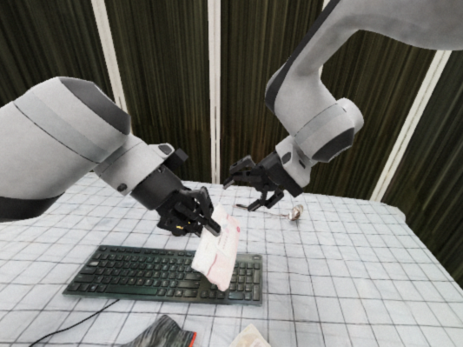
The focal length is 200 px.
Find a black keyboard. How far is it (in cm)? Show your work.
Pixel: (104, 267)
Endpoints: (161, 301), (164, 248)
Apparent span = sqrt((164 - 161)^2 + (301 - 248)^2) = 53 px
True span ≈ 13.3 cm
Distance = focal length * true span / apparent span = 200 * 13.3 / 53 = 50.2 cm
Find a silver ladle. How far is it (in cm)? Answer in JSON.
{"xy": [295, 213], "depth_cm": 75.2}
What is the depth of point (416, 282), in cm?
55.8
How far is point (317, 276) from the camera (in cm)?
54.5
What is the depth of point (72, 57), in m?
0.919
